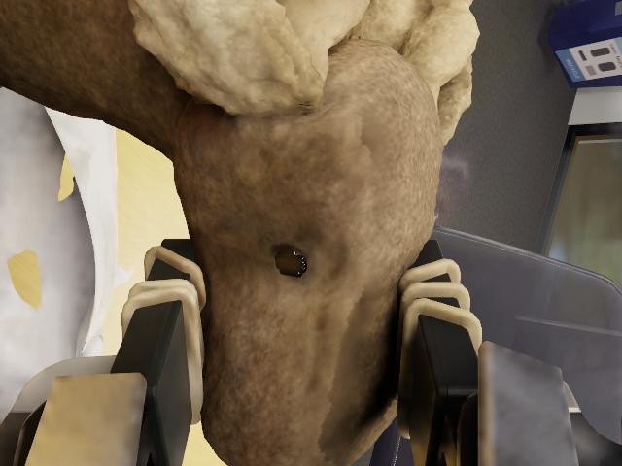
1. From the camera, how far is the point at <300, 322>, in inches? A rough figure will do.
4
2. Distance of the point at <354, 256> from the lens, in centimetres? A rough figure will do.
9
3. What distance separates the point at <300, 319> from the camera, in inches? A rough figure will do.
4
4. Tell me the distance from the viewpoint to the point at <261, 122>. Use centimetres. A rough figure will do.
9
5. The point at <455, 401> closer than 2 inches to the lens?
no
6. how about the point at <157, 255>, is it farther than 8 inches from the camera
no
